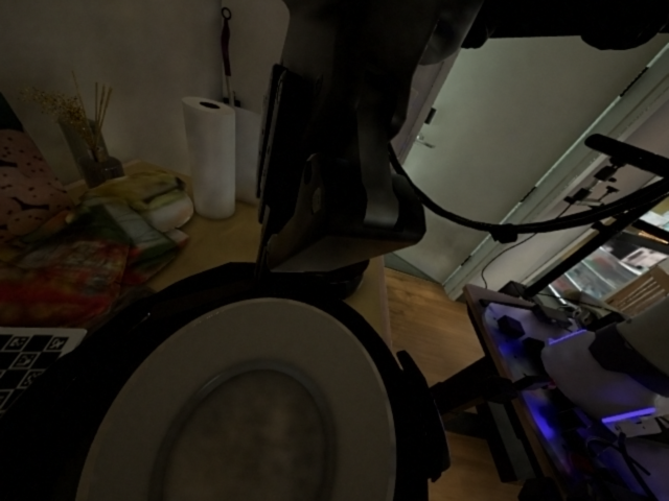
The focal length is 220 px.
**Question:** Quick one: the food packet at x=179, y=211 nearer the lens than the spot at x=276, y=195?
**Answer:** No.

**Question:** How far off is the yellow packet at x=135, y=186 from whoever took this picture (cm)?
**Answer:** Roughly 56.2 centimeters from the viewpoint.

**Question:** Distance from camera: which is greater, the green packet at x=141, y=246 or the spot at x=355, y=67?
**Answer:** The green packet at x=141, y=246 sits farther back.

**Question:** Identify the one closer to the camera: the snack bag at x=46, y=255 or the spot at x=206, y=43.
**Answer:** The snack bag at x=46, y=255 is closer.

**Question:** Distance from the snack bag at x=46, y=255 to the food packet at x=179, y=211 (cm)?
**Answer:** Around 24.8 centimeters.

**Question:** between the spot at x=115, y=414 and the spot at x=204, y=365 which is further from camera
**Answer:** the spot at x=204, y=365

